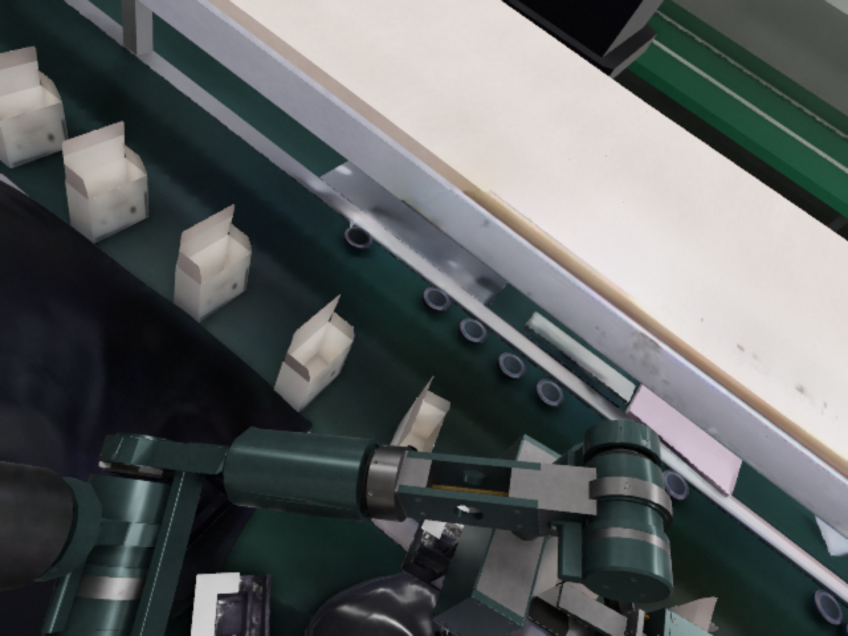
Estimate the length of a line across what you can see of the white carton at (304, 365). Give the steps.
True size: about 14.6 cm
Edge pixels: (277, 393), (346, 323)
Apparent size = sqrt((346 - 277)^2 + (393 - 323)^2) = 98 px
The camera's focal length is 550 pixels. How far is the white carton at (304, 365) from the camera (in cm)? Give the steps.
Distance from the camera = focal length * true size / apparent size = 550 * 14.6 / 98 = 81.9 cm
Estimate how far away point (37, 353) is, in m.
0.612
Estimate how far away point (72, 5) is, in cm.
119.7
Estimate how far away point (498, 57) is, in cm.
63.0
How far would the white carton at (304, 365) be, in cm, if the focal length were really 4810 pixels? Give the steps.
Distance from the camera = focal length * true size / apparent size = 4810 * 14.6 / 98 = 716.6 cm
